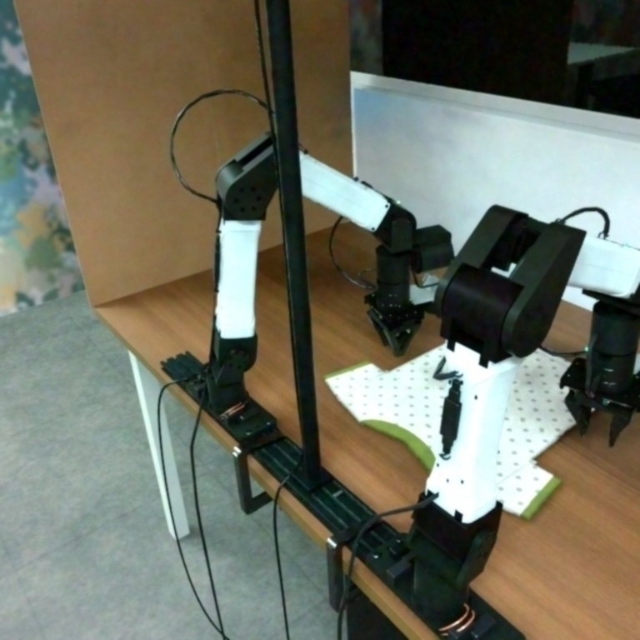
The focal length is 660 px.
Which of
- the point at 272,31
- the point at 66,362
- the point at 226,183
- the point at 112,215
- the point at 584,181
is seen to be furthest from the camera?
the point at 66,362

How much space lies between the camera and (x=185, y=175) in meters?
1.53

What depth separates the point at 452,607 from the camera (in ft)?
2.41

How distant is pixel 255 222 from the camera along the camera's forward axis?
0.96 m

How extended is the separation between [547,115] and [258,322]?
0.74 meters

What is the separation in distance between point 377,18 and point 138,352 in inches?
40.81

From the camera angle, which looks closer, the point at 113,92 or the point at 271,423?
the point at 271,423

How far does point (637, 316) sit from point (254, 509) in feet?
2.08

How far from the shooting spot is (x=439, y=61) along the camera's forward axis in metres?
1.56

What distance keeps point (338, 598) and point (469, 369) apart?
1.431ft

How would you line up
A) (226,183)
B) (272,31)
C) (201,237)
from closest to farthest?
(272,31)
(226,183)
(201,237)

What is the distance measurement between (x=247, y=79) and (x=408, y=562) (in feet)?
3.85

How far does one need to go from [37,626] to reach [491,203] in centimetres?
150.5

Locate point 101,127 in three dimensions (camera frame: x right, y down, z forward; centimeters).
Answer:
(-45.9, -40.3, 138.3)

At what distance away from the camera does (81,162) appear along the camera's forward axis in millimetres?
1383

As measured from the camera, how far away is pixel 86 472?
2118mm

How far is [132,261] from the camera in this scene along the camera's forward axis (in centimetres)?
153.0

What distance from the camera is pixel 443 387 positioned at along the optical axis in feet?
3.83

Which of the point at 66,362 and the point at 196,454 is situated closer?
the point at 196,454

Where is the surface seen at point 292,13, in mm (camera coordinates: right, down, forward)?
(-66, -728, 1568)

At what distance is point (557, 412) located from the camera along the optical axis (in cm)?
109.3

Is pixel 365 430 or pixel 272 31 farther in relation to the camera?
pixel 365 430

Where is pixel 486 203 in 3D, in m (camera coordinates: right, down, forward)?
(0.384, -0.268, 1.523)
